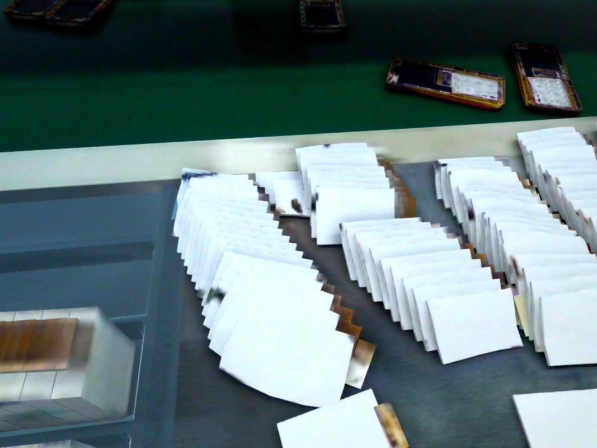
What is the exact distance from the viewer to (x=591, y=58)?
0.45 metres

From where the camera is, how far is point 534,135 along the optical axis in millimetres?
342

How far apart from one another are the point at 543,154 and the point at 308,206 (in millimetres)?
209

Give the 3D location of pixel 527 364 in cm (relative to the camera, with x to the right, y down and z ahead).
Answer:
(14.4, 8.8, 23.4)

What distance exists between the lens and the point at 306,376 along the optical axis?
22.3cm

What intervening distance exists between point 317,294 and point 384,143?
0.569 ft

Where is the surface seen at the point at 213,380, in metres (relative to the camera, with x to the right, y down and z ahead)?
(-0.051, 0.093, 0.229)

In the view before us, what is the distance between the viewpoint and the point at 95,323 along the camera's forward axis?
18.9 cm

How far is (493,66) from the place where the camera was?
0.43 metres

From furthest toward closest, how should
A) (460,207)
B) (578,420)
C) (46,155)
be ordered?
(46,155) > (460,207) > (578,420)

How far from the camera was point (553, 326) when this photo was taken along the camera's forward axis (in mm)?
232

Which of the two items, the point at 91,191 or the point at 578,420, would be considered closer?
the point at 578,420

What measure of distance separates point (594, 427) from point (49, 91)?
524 millimetres

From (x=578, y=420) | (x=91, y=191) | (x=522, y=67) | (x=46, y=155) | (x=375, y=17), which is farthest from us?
(x=375, y=17)

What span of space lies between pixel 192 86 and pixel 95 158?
12.9cm

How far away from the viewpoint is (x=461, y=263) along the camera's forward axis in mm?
252

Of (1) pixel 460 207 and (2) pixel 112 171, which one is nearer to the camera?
(1) pixel 460 207

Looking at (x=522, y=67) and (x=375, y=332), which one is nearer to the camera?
(x=375, y=332)

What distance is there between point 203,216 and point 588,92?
431mm

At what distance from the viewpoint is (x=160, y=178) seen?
32.1 centimetres

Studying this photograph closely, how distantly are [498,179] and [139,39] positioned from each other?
42.1 cm

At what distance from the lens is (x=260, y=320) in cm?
23.4

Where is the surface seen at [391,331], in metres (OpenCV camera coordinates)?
(0.061, 0.070, 0.247)
